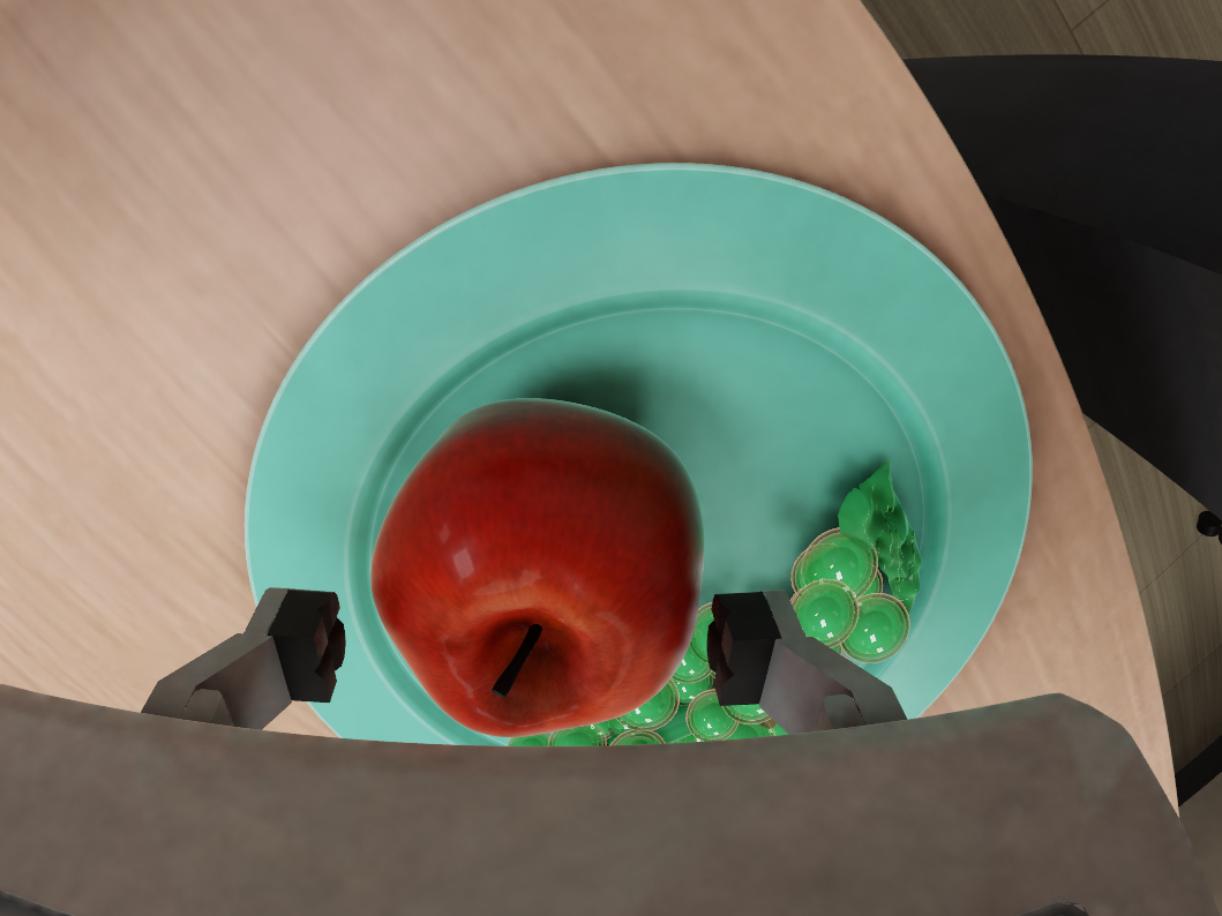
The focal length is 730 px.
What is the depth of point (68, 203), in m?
0.167
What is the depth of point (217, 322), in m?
0.182
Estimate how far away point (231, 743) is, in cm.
9.1
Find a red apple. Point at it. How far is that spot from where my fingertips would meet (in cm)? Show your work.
Where the fingertips would meet: at (524, 617), depth ≈ 14.7 cm
Red apple: at (475, 555), depth ≈ 11.9 cm
Forward = object depth − fingertip depth = 11.9 − 14.7 = -2.8 cm
Right of the fingertips ≈ -0.7 cm
Down from the fingertips ≈ -1.9 cm
Total distance = √(forward² + right² + down²) = √((-2.8)² + (-0.7)² + (-1.9)²) = 3.5 cm
